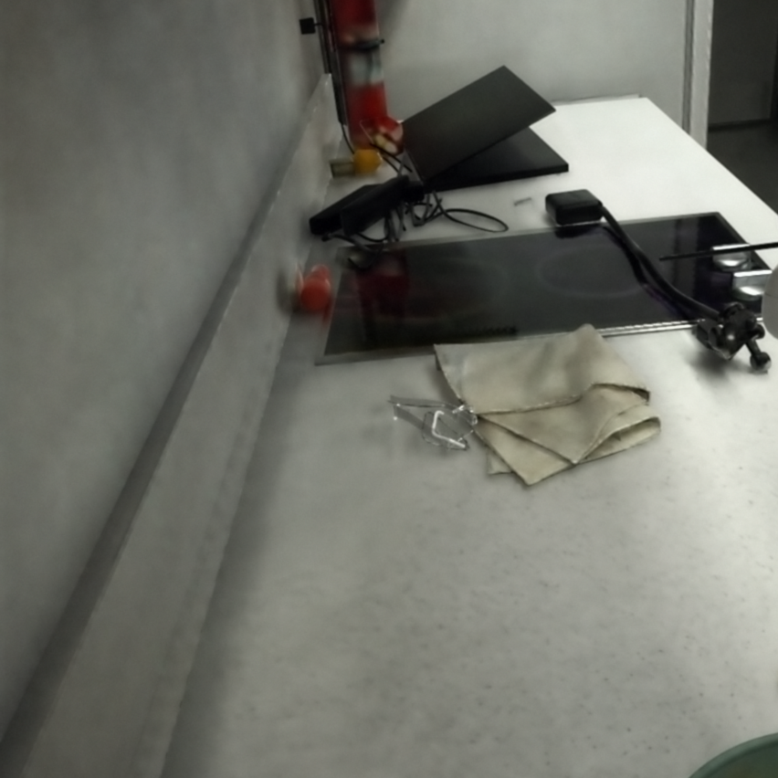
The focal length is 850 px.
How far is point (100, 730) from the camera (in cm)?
41.9
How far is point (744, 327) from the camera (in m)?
0.75
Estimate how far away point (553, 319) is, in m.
0.88
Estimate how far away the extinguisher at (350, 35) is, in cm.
144.0
